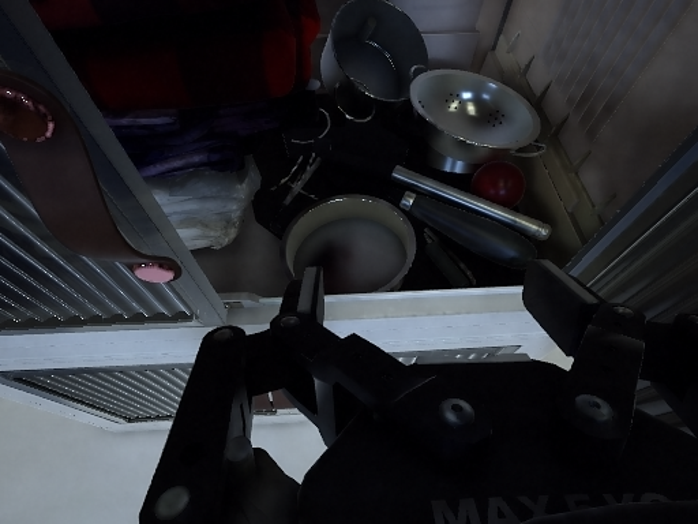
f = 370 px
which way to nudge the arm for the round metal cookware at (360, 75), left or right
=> left
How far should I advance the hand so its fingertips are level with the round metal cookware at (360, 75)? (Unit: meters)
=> 0.21 m
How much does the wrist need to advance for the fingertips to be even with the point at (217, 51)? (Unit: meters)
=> 0.06 m
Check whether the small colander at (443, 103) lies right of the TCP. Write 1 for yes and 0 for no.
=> 1
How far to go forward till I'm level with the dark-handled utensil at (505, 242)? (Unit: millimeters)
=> 78 mm
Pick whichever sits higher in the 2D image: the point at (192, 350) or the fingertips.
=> the fingertips
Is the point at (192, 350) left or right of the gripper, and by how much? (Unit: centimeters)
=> left by 13 cm
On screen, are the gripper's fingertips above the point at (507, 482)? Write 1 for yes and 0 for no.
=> 1
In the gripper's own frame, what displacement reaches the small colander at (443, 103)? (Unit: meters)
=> right by 0.06 m, up by 0.07 m, forward by 0.19 m
